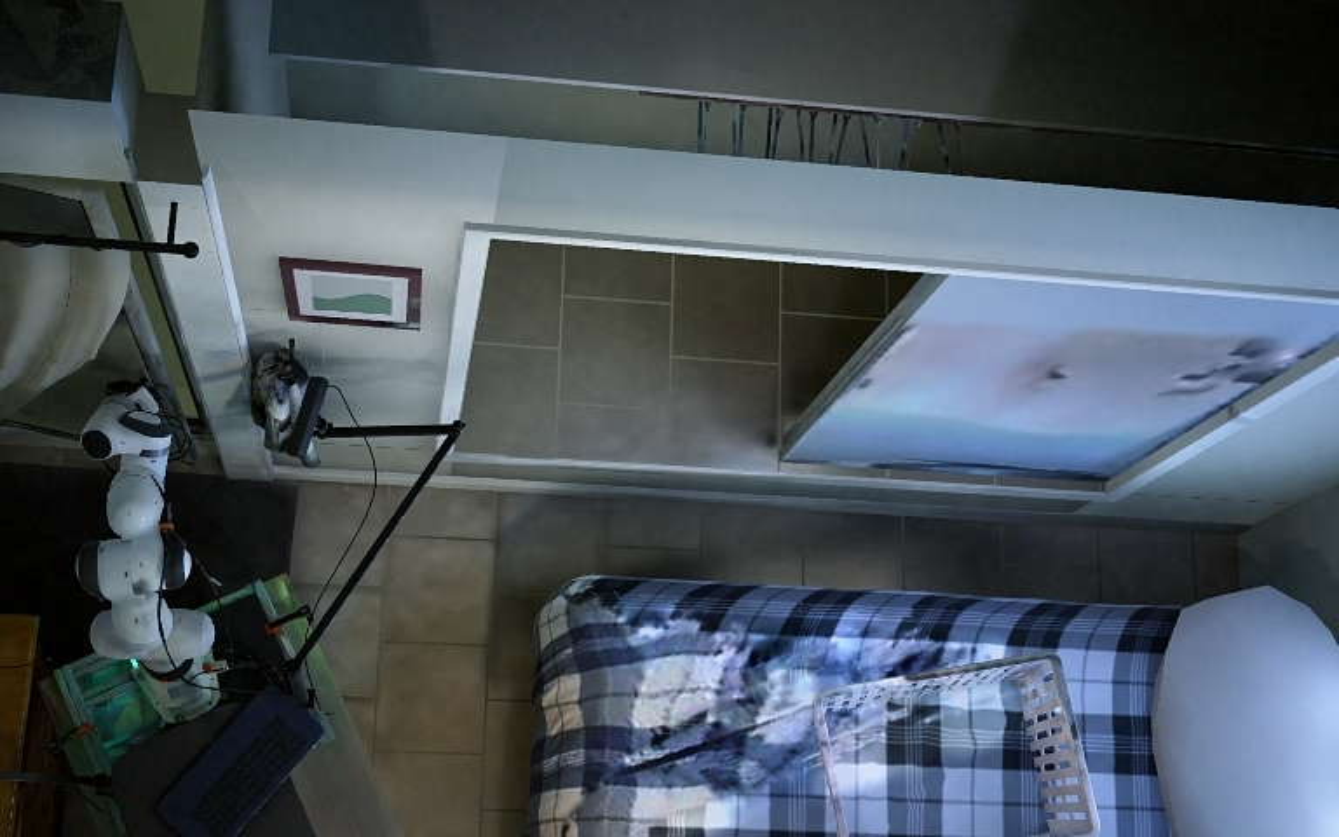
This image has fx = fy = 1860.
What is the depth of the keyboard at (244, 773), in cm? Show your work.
Physical size ≈ 17.1 cm
Opposite edges: (212, 744), (269, 796)
Size in pixels = sqrt((269 - 212)^2 + (796 - 744)^2) = 77 px
Distance = focal length * physical size / size in pixels = 1860 * 17.1 / 77 = 413.1 cm
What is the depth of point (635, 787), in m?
4.43
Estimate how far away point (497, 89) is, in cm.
483.0
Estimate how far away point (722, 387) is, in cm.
509.4
